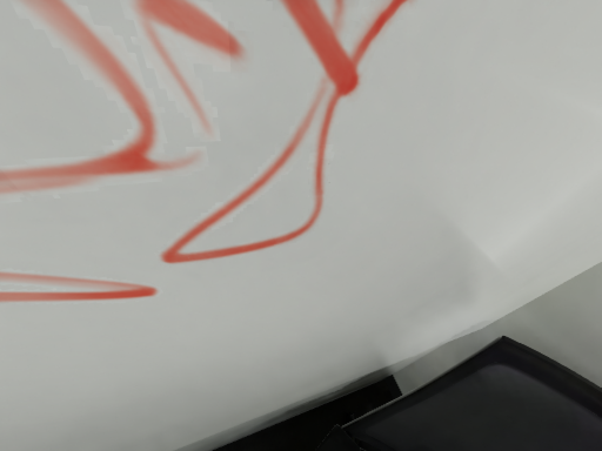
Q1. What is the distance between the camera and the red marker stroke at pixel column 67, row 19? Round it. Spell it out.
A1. Three centimetres

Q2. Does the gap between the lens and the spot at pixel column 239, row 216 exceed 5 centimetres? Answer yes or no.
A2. Yes

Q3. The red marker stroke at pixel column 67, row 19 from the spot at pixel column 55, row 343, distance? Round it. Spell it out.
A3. Ten centimetres

